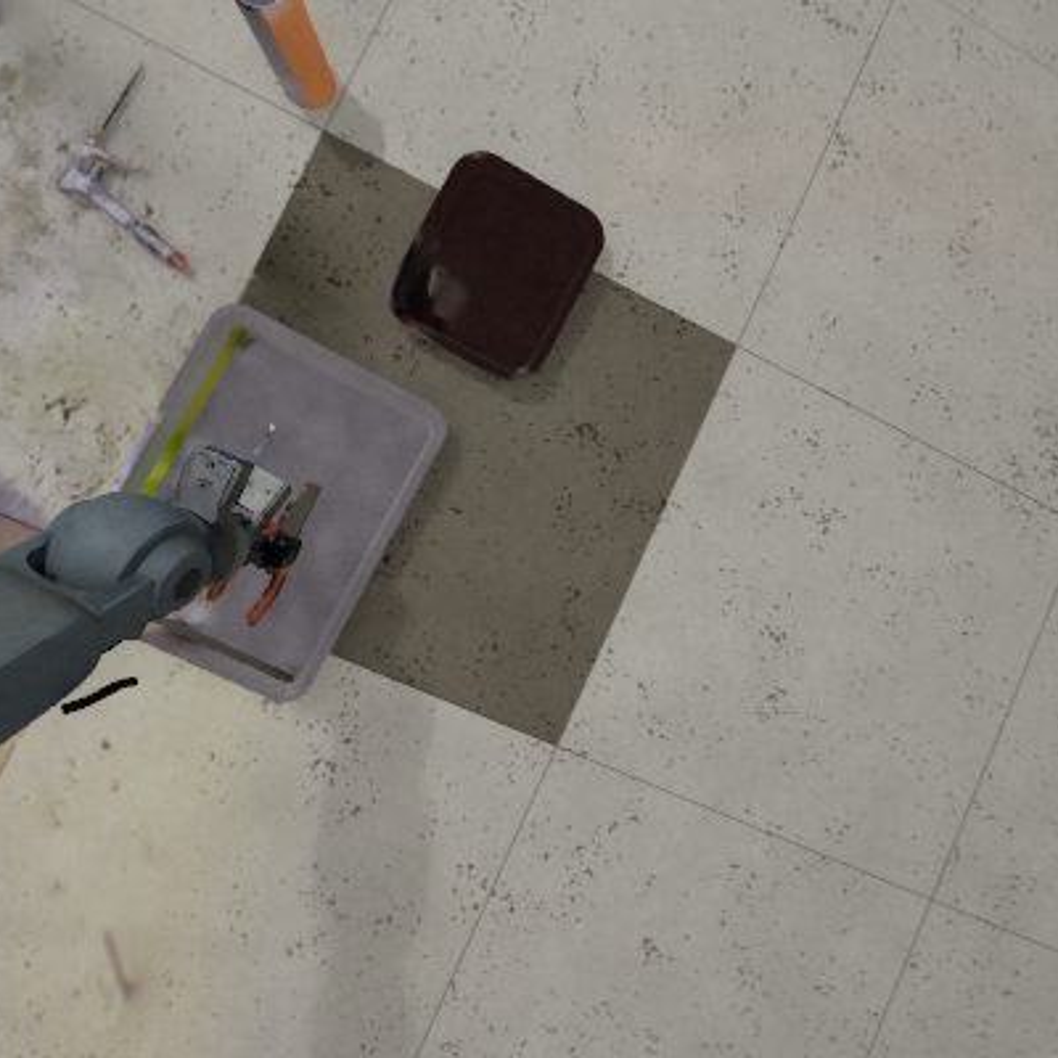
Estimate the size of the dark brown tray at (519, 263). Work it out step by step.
True span ≈ 24.5 cm
Edge pixels: (451, 351), (542, 182)
Apparent span = sqrt((542 - 451)^2 + (351 - 182)^2) = 192 px
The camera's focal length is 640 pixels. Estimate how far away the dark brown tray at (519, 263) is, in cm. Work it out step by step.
Depth = focal length * true span / apparent span = 640 * 24.5 / 192 = 81.7 cm
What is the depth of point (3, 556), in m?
0.427
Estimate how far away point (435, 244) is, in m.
0.810
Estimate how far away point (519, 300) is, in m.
0.826
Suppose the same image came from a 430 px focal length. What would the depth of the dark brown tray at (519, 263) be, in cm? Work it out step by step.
Depth = focal length * true span / apparent span = 430 * 24.5 / 192 = 54.9 cm
